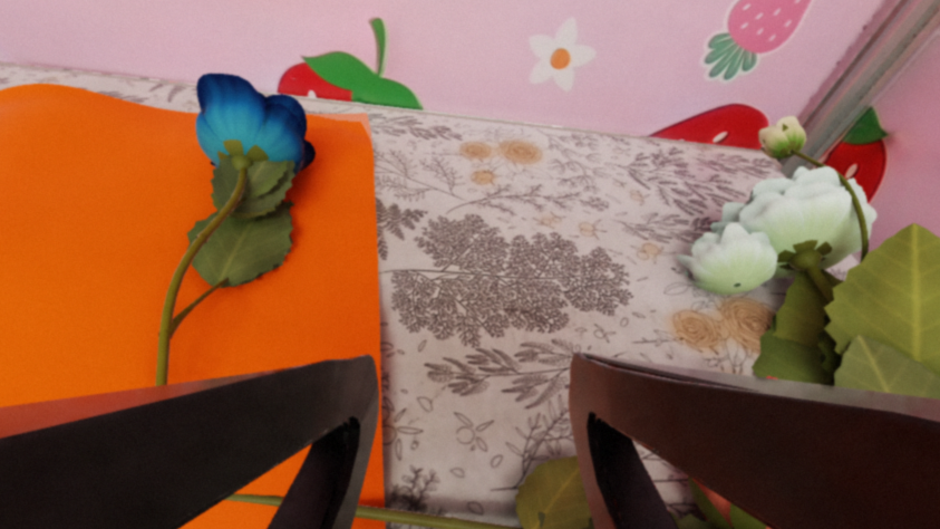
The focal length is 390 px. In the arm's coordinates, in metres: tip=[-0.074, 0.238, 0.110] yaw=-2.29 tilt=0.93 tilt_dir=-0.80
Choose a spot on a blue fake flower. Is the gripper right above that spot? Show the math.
Blue fake flower: at (269, 131)
Where the gripper would land: (445, 504)
Error right in the picture ≈ -0.122 m
Error up in the picture ≈ 0.190 m
Picture right, in the arm's axes = (cos(yaw), sin(yaw)) = (cos(-2.29), sin(-2.29)) = (-0.659, -0.752)
Picture up, in the arm's axes = (-sin(yaw), cos(yaw)) = (0.752, -0.659)
Move = error right * picture right + error up * picture up = -0.122 * (-0.659, -0.752) + 0.190 * (0.752, -0.659) = (0.223, -0.033) m
Goal = tip + move = (-0.074, 0.238) + (0.223, -0.033) = (0.149, 0.205) m
Distance to move = sqrt(0.223^2 + (-0.033)^2) = 0.225 m
Lined up (within 0.02 m)? 0.225 >= 0.02, so no
